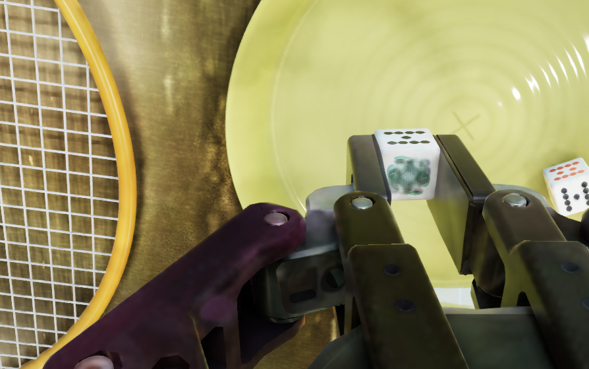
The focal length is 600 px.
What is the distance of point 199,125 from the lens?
247 mm

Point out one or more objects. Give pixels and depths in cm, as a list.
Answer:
- orange badminton racket (128, 194): 24.9 cm
- white die (570, 181): 23.1 cm

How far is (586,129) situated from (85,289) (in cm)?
23.3

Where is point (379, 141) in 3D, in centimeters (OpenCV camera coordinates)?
(2.3, -1.1, 16.1)

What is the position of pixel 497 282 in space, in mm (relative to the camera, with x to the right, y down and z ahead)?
(44, 21, 129)

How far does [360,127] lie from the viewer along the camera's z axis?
0.240 m

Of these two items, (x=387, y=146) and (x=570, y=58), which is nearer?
(x=387, y=146)

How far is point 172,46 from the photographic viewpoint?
23.2 cm

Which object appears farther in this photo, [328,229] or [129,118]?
[129,118]

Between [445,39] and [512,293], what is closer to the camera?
[512,293]

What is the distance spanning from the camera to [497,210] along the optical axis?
4.78 inches

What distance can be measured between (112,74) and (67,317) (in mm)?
123

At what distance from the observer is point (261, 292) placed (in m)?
0.122

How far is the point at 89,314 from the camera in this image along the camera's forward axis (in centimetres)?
27.9

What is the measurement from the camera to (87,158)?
10.05 inches

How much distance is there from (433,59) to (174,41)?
0.099 meters

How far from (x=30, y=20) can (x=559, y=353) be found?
218 mm

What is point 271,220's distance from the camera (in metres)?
0.118
